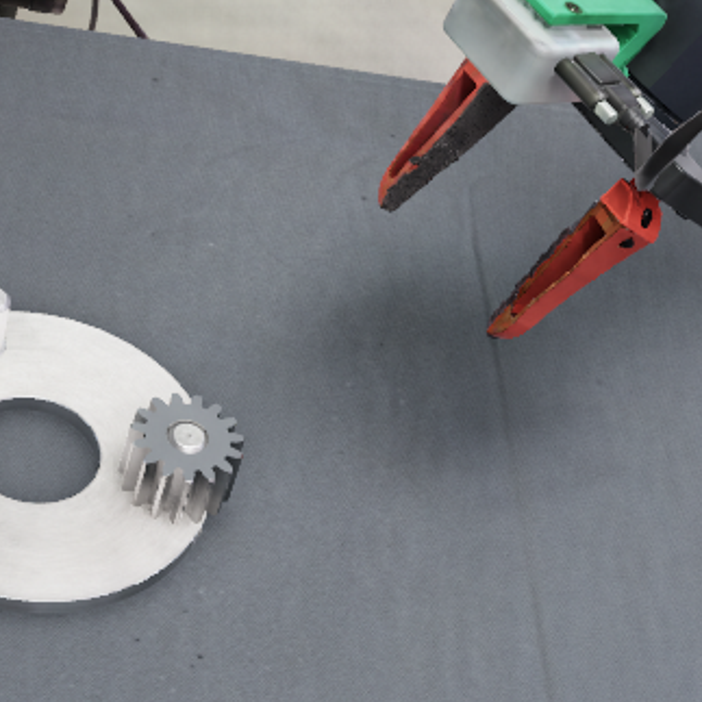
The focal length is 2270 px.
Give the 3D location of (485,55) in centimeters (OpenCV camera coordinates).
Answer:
(4.3, -9.5, 72.8)

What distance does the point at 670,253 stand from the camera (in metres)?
1.007

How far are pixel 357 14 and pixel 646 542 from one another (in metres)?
1.728

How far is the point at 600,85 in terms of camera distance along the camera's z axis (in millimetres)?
717

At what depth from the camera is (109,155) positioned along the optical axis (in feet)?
3.147

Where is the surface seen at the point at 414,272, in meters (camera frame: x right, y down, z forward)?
(0.027, -0.033, 0.957)

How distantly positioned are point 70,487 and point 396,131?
26.7 centimetres

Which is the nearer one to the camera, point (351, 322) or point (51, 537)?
point (51, 537)

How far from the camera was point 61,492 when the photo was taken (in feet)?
2.724

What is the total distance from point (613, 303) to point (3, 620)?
0.321 metres

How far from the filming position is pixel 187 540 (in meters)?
0.820

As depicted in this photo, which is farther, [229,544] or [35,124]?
[35,124]

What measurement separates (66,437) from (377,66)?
168.8cm

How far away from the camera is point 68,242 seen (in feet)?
3.012

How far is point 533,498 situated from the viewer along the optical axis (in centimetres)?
88.7

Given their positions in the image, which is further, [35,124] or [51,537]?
[35,124]

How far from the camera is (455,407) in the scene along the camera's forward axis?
0.909 m
